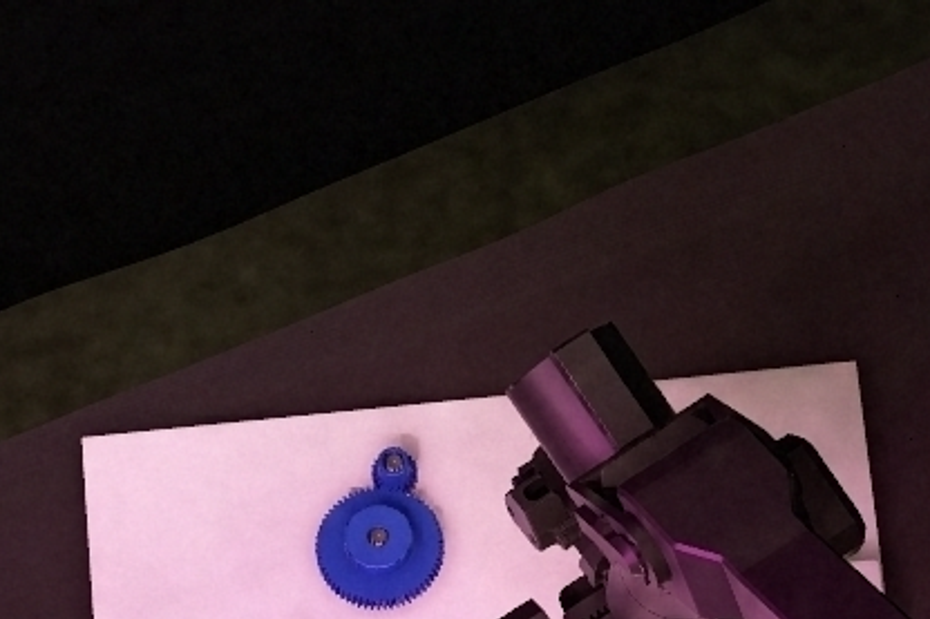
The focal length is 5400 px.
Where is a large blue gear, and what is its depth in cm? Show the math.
Location: (396, 577)
Edges: (315, 547), (444, 547)
Span in the image = 444 - 315 = 129 px
Physical span: about 6.3 cm
Distance from the camera = focal length * physical span / span in the image = 5400 * 6.3 / 129 = 263.7 cm
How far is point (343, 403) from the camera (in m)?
2.68
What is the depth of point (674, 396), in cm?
265.3
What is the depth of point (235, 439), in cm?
266.8
